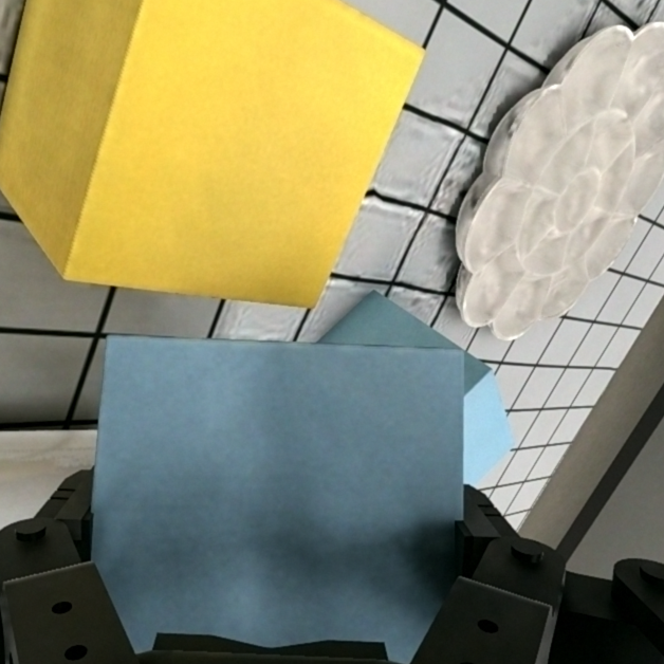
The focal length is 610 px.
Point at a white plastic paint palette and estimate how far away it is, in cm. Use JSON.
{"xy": [531, 211], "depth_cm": 32.2}
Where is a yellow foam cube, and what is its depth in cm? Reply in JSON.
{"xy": [209, 51], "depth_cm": 11.7}
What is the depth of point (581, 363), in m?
0.48
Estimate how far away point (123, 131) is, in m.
0.12
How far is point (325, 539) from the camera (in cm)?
11.5
